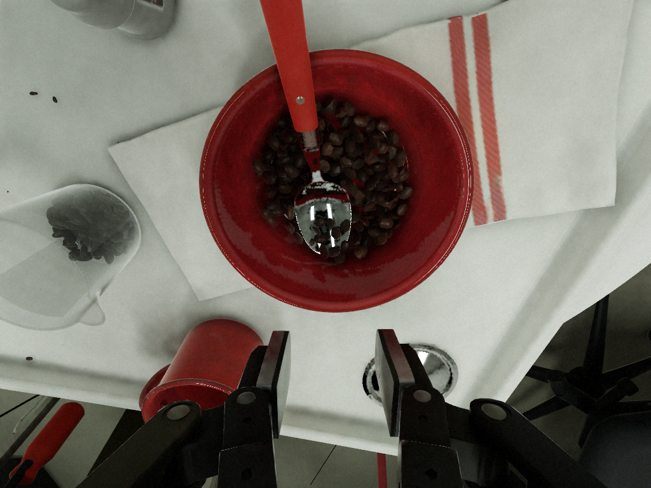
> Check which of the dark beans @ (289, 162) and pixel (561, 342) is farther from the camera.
Pixel (561, 342) is more distant.
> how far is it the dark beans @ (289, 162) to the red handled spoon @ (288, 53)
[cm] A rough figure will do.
Around 9 cm.
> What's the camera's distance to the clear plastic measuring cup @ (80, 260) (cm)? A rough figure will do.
Depth: 20 cm.
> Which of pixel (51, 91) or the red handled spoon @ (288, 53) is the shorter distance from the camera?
The red handled spoon @ (288, 53) is closer to the camera.
